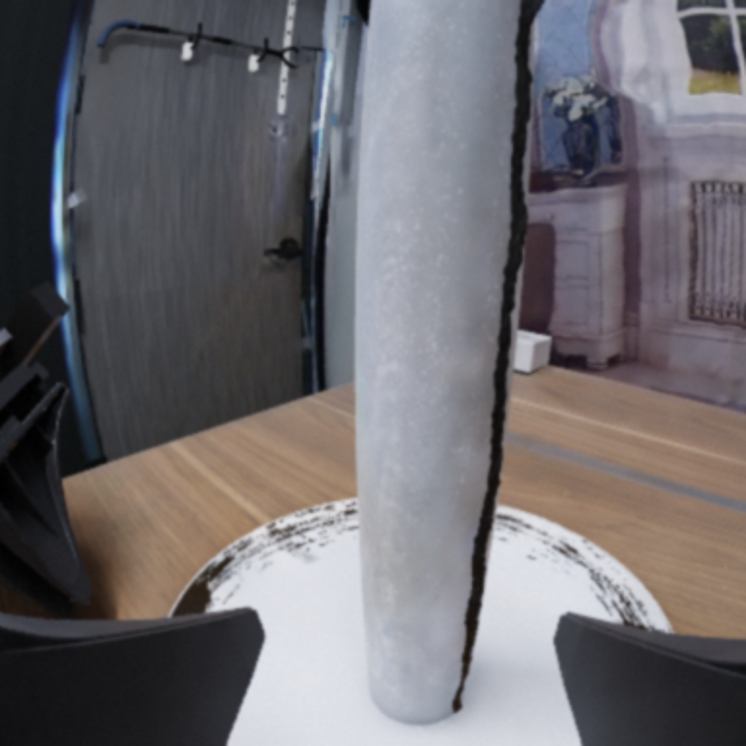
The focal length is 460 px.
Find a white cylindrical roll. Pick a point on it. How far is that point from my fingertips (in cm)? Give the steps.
Where the fingertips would meet: pixel (406, 631), depth: about 10.1 cm
White cylindrical roll: pixel (465, 78), depth: about 8.9 cm
Ahead = object depth - fingertip depth = 8.9 - 10.1 = -1.2 cm
Right of the fingertips: about 1.4 cm
Down from the fingertips: about -12.9 cm
Straight-line distance = sqrt(ahead^2 + right^2 + down^2) = sqrt((-1.2)^2 + 1.4^2 + (-12.9)^2) = 13.0 cm
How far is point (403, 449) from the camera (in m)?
0.12
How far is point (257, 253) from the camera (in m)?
1.64
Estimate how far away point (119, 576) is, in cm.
22.4
